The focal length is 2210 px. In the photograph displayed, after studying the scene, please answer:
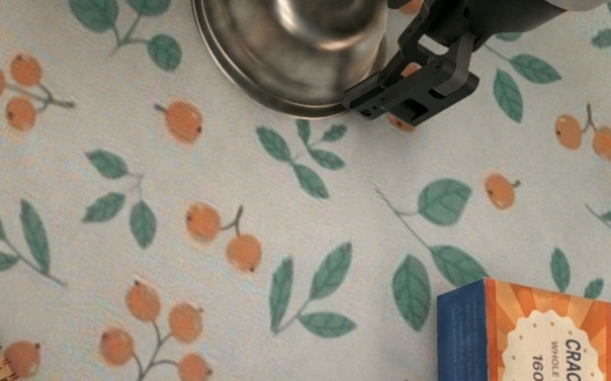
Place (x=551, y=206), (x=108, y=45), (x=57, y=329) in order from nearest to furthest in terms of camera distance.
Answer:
1. (x=57, y=329)
2. (x=108, y=45)
3. (x=551, y=206)

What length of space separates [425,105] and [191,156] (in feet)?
0.431

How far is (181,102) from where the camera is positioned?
4.007 ft

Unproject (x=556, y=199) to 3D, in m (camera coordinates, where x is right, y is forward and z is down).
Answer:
(0.153, 1.343, 0.006)

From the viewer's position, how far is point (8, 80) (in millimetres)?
1167

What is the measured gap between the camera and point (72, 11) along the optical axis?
120.5 cm

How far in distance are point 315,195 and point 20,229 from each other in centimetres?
18.7

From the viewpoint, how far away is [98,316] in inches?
44.99

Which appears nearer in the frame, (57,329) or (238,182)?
(57,329)

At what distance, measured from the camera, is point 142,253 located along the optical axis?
46.11 inches

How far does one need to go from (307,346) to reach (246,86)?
0.154 m

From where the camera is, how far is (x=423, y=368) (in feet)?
4.071

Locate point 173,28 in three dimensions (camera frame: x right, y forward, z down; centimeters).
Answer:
(-7.4, 123.8, -9.1)

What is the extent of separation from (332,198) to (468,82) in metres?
0.115

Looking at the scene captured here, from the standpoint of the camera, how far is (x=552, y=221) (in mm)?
1334

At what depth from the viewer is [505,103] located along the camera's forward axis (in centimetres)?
135.0

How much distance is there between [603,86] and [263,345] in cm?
33.3

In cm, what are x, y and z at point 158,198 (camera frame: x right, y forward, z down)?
(-7.9, 118.9, 0.4)

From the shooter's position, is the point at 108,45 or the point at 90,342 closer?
the point at 90,342

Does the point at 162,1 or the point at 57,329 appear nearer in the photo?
the point at 57,329

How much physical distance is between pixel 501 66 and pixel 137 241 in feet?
0.984

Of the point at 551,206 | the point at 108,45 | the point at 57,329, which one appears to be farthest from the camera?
the point at 551,206

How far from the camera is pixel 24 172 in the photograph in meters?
1.152
